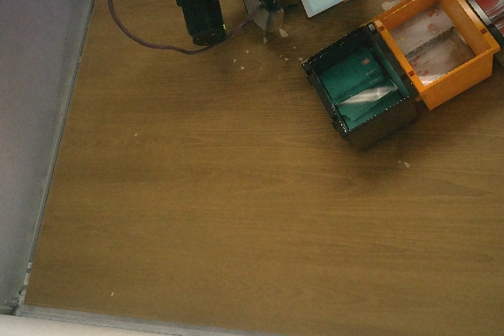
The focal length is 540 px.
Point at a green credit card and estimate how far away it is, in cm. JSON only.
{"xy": [343, 73], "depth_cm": 85.8}
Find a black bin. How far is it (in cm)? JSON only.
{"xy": [365, 36], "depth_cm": 84.5}
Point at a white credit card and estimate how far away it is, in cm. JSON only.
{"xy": [433, 18], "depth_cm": 83.4}
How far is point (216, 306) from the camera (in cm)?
83.0
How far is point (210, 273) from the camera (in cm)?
84.8
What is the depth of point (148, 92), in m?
0.99
